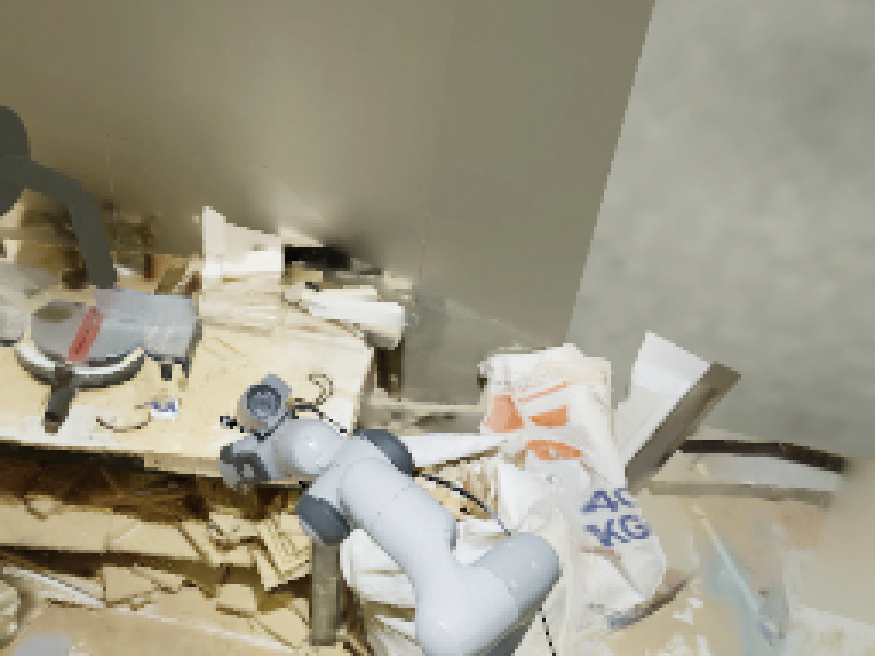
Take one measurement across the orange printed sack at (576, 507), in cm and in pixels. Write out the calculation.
Actual size ≈ 76.0 cm
Endpoints: (532, 353), (608, 618)
Apparent size = sqrt((608 - 532)^2 + (618 - 353)^2) = 276 px
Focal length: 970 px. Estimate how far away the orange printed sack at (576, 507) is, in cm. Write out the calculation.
Depth = focal length * actual size / apparent size = 970 * 76.0 / 276 = 267.1 cm
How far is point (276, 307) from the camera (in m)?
2.381
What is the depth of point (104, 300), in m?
2.362
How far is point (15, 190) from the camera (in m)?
2.218
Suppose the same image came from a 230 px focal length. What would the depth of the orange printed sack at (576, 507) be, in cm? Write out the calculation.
Depth = focal length * actual size / apparent size = 230 * 76.0 / 276 = 63.3 cm
